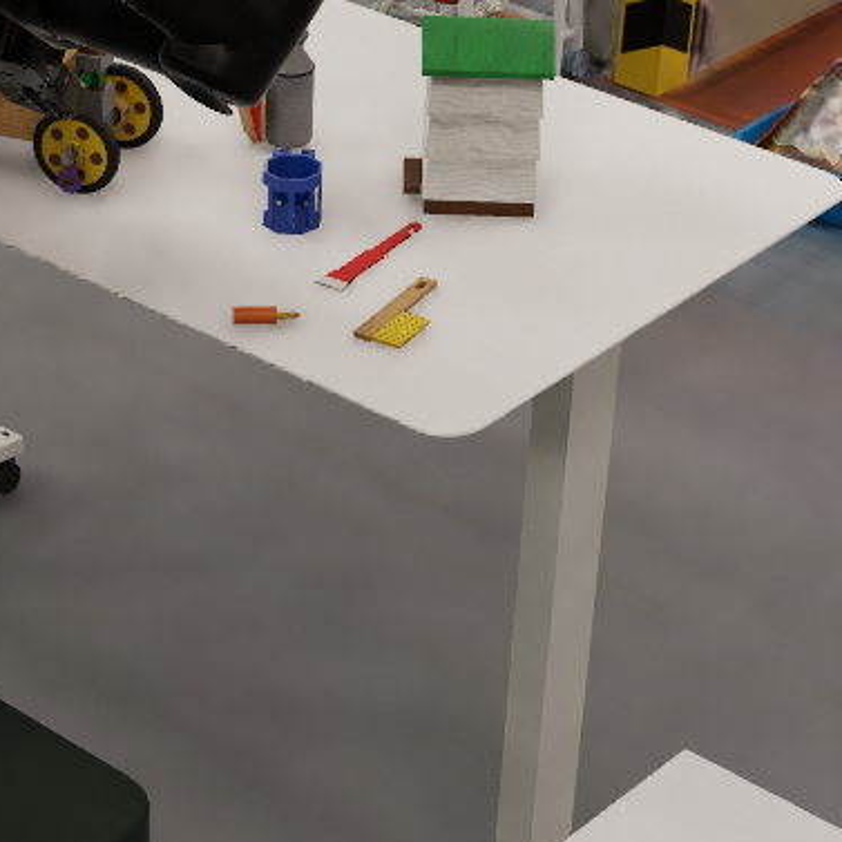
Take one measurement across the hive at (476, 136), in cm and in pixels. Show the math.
Physical span ≈ 17.0 cm
Edge pixels: (467, 214), (491, 18)
Span in pixels = √((491 - 467)² + (214 - 18)²) = 197 px
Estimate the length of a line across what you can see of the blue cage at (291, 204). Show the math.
Physical span ≈ 7.4 cm
Edge pixels: (291, 151), (291, 234)
Span in pixels = 234 - 151 = 83 px
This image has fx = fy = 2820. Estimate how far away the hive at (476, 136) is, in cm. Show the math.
Distance from the camera = focal length × physical span / span in pixels = 2820 × 17.0 / 197 = 243.4 cm
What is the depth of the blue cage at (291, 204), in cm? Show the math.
Distance from the camera = focal length × physical span / span in pixels = 2820 × 7.4 / 83 = 251.4 cm
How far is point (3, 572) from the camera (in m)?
3.377
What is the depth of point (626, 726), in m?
3.157
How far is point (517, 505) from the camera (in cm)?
353.2
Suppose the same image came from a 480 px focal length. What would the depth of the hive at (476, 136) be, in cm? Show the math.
Distance from the camera = focal length × physical span / span in pixels = 480 × 17.0 / 197 = 41.4 cm
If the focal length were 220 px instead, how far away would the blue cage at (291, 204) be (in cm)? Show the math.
Distance from the camera = focal length × physical span / span in pixels = 220 × 7.4 / 83 = 19.6 cm
